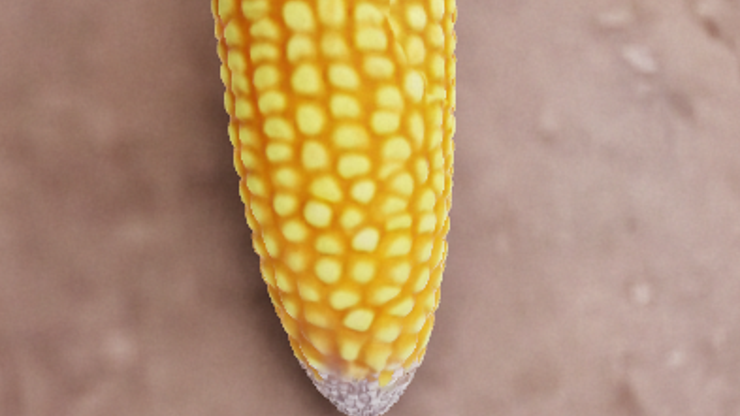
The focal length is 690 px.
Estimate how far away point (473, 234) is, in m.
0.200
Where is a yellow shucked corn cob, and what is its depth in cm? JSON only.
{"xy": [343, 93], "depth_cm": 12.9}
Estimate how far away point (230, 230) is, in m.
0.170
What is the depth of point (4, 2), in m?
0.155
